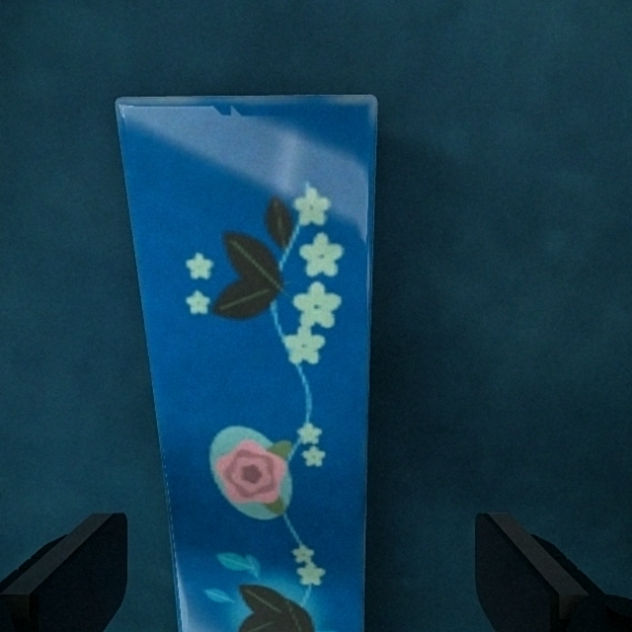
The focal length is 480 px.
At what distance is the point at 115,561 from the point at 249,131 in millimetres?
100

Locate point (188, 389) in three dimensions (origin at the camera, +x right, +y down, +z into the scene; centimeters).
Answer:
(-3.0, 1.7, 11.0)

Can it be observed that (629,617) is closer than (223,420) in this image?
Yes

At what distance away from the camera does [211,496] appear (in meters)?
0.118

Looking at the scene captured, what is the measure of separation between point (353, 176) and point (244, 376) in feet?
0.164

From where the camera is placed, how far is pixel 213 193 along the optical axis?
97mm

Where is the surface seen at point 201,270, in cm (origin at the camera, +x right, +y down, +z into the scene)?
(-2.4, -1.0, 10.2)

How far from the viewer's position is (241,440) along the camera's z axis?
11.4 centimetres

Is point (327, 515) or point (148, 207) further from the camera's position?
point (327, 515)

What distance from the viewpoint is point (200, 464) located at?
11.6cm

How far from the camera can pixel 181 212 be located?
0.098m

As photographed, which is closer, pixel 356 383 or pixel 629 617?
pixel 629 617

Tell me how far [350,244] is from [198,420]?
0.054m

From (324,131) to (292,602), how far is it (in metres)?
0.116

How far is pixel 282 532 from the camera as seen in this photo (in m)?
0.120

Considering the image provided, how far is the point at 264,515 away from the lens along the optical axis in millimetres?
119

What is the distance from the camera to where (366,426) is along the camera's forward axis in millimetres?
112

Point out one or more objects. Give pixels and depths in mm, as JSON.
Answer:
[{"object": "long blue box", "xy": [245, 295], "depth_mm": 103}]
